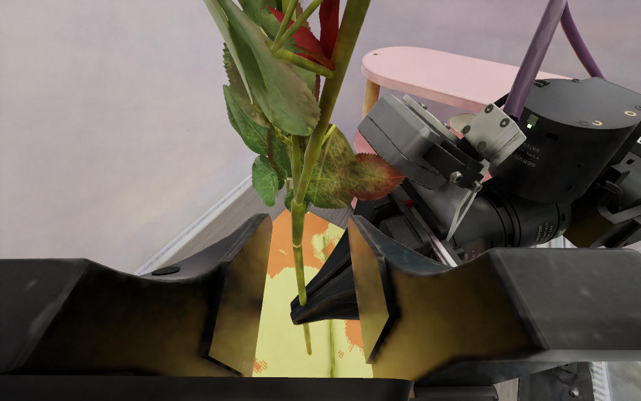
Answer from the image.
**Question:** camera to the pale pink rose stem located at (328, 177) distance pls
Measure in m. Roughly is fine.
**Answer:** 0.11 m

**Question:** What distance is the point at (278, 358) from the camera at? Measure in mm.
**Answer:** 495 mm

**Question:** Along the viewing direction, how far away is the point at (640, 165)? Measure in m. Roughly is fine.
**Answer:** 0.20 m

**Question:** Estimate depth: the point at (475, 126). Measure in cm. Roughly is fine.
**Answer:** 12 cm

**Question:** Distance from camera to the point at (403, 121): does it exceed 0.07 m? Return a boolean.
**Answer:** True

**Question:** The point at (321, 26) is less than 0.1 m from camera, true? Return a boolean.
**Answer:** True

